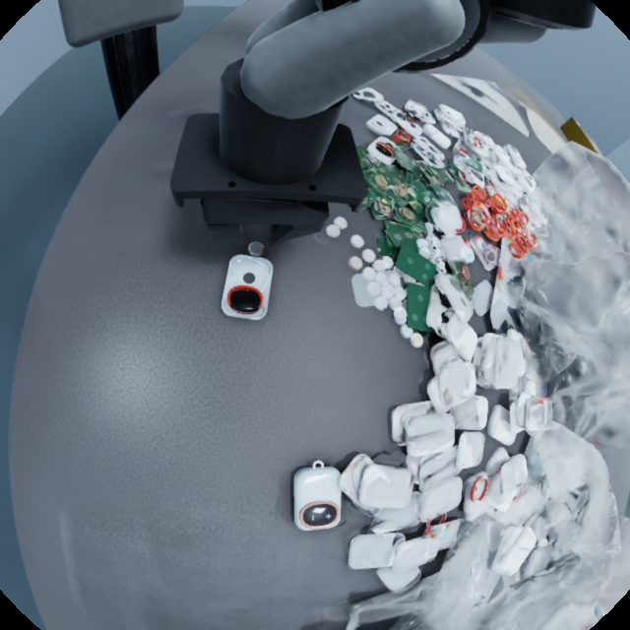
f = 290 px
range delta the point at (134, 97) minus the point at (416, 336):
4.6 inches
the point at (467, 449) depth value:
8.6 inches
the point at (385, 113) distance from viewpoint:
14.0 inches
more distant of the point at (279, 46) / the point at (275, 159):
the point at (275, 159)
the point at (315, 8) z distance from camera:
2.6 inches
the point at (467, 449) to the point at (385, 113) dist:
17.8 inches
distance from the point at (275, 159) to the point at (134, 97):
21.8 inches
